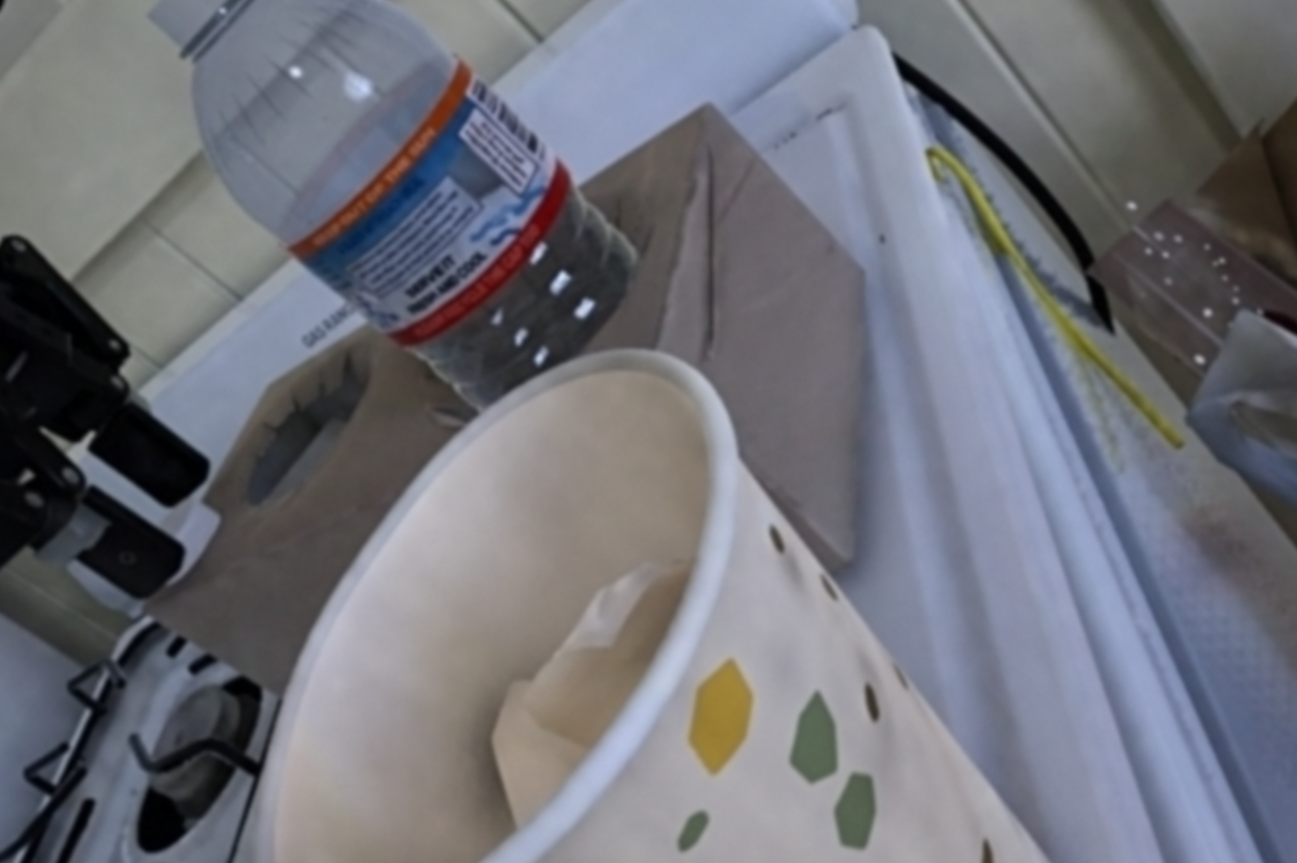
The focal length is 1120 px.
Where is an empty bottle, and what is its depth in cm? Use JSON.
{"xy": [379, 197], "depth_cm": 25.4}
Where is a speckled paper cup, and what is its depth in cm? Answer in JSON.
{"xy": [760, 779], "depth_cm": 13.1}
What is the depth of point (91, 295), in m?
0.702
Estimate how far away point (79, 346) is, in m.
0.398
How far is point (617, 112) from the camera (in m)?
0.520
